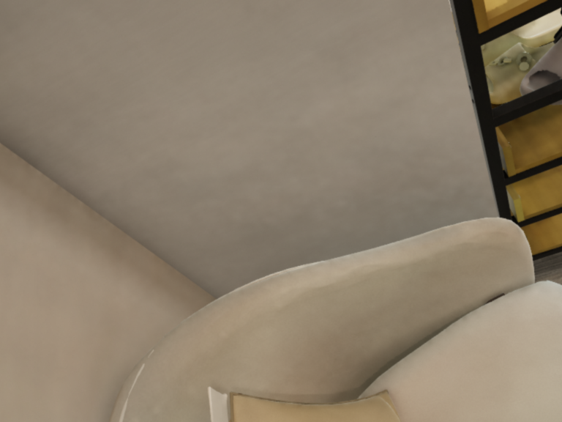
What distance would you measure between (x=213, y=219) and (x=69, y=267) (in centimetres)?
27.0

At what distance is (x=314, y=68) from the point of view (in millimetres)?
630

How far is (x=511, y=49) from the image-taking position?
991mm

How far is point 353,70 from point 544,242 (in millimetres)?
834

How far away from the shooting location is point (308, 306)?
0.748 m

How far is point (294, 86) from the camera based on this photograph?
2.130 ft

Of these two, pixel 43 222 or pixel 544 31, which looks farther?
pixel 544 31

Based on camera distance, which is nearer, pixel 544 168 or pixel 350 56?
pixel 350 56

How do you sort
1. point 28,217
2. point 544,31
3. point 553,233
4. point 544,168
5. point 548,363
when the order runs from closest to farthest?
point 28,217, point 548,363, point 544,168, point 544,31, point 553,233

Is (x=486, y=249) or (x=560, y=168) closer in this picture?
(x=486, y=249)

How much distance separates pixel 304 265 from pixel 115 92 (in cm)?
39.8

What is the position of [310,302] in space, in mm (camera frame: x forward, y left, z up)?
(744, -49, -153)

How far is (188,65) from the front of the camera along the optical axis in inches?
23.88

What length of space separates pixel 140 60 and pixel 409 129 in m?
0.428

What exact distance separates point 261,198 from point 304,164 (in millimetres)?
110

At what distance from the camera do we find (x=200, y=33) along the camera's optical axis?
0.574 m

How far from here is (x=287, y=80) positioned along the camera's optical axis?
0.641 metres

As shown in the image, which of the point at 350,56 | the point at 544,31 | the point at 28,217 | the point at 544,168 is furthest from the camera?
the point at 544,31

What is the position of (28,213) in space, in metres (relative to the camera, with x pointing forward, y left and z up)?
(0.670, 0.385, -0.004)

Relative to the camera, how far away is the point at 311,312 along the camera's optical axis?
759mm

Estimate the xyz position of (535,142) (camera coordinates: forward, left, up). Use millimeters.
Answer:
(923, -515, 139)

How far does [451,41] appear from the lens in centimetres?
62.1

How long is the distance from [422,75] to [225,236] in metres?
0.474
